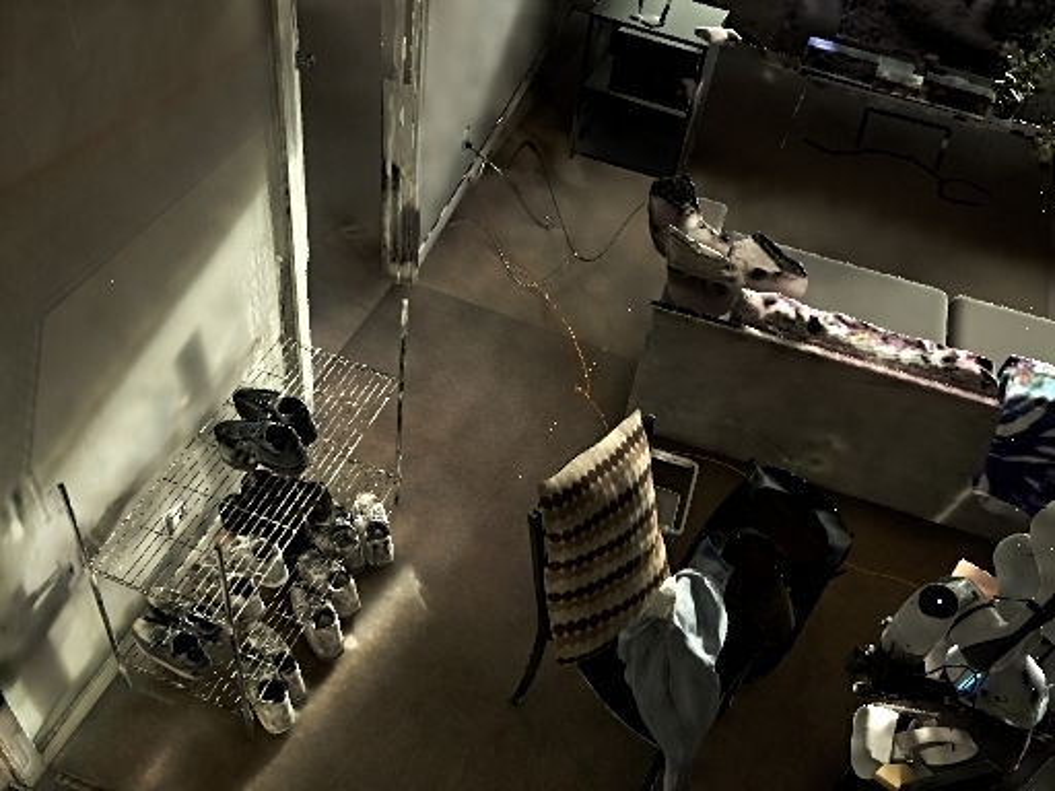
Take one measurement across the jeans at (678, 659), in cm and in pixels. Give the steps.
Physical size ≈ 23.9 cm
Edge pixels: (616, 653), (714, 663)
Apparent size = √((714 − 616)² + (663 − 653)²) = 99 px
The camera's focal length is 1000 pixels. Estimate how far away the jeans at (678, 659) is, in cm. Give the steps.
Depth = focal length × physical size / apparent size = 1000 × 23.9 / 99 = 241.4 cm
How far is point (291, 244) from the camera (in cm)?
300.8
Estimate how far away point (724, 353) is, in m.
3.090
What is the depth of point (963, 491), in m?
3.244
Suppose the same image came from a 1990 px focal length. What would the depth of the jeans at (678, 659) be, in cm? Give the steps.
Depth = focal length × physical size / apparent size = 1990 × 23.9 / 99 = 480.4 cm
